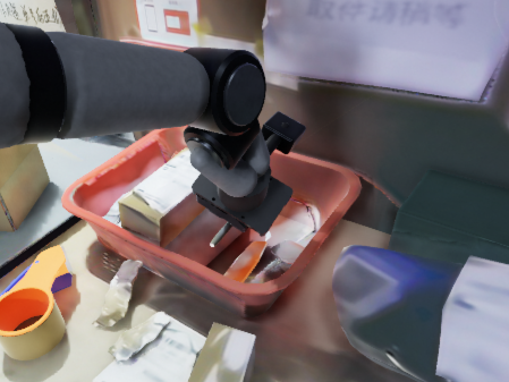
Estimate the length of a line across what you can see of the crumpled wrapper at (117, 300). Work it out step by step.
Actual size ≈ 10.2 cm
Edges: (106, 326), (135, 260)
Apparent size = √((135 − 106)² + (326 − 260)²) = 72 px
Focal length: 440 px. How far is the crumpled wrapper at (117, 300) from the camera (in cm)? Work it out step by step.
Distance from the camera = focal length × actual size ÷ apparent size = 440 × 10.2 ÷ 72 = 62.3 cm
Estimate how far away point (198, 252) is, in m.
0.630
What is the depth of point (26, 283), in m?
0.578
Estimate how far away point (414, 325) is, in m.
0.436
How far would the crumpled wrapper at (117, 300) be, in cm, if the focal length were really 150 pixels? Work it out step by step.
Distance from the camera = focal length × actual size ÷ apparent size = 150 × 10.2 ÷ 72 = 21.2 cm
